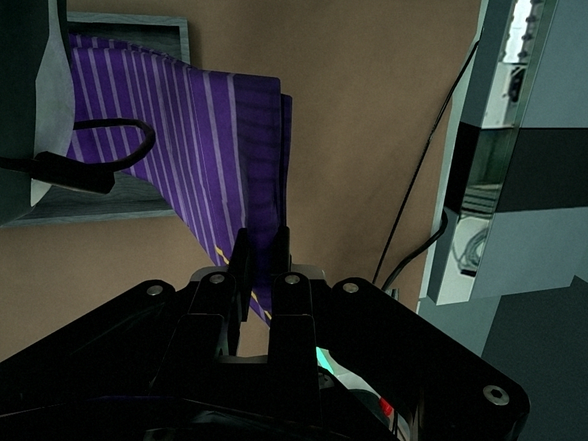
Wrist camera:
Operator: The spot at x=120, y=156 or the spot at x=244, y=366, which one's closer?
Robot: The spot at x=244, y=366.
Operator: Compare the spot at x=164, y=156 with the spot at x=243, y=23: which one is closer to the camera?
Robot: The spot at x=164, y=156.
Operator: Between the spot at x=244, y=366 and the spot at x=243, y=23, how far is it? Roughly is fine.
Robot: 0.43 metres.
Operator: How far do you reckon the spot at x=164, y=156 is from the spot at x=120, y=156? Roughly is fine.
Robot: 0.11 metres.
Operator: Is the spot at x=209, y=41 farther from the camera than the spot at x=208, y=361? Reply YES or NO.
Robot: YES.
Operator: How far does the spot at x=227, y=6 lie from the point of view of this shot? Roughly is fine.
Robot: 0.42 metres.
